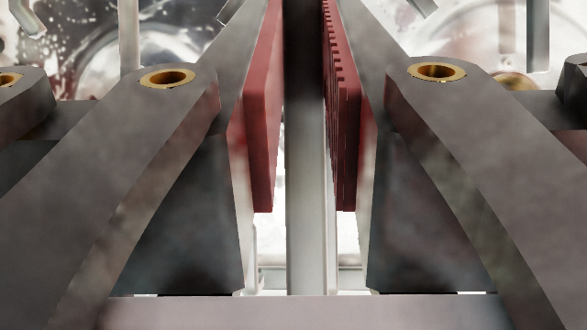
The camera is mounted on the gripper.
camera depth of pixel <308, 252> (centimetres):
10.7
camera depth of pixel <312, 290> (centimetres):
10.6
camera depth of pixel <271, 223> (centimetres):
32.1
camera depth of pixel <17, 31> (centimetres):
33.3
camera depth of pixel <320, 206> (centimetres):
10.7
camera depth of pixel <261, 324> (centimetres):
2.6
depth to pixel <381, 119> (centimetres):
4.8
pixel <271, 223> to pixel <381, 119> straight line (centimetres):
27.8
